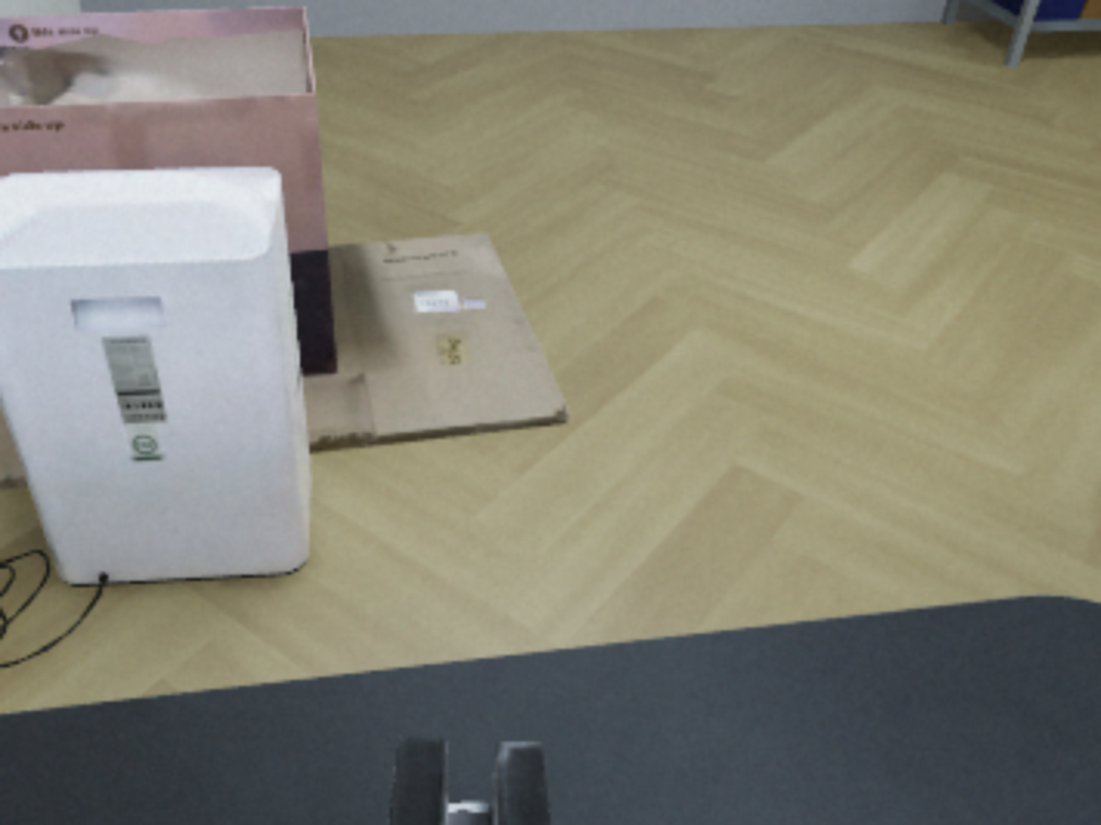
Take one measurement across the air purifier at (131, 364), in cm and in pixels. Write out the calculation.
True size ≈ 54.5 cm
Edges: (111, 170), (154, 583)
Size in the image = √((154 - 111)² + (583 - 170)²) = 415 px
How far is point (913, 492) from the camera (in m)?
1.569
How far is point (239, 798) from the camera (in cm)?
32.8
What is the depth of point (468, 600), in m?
1.390
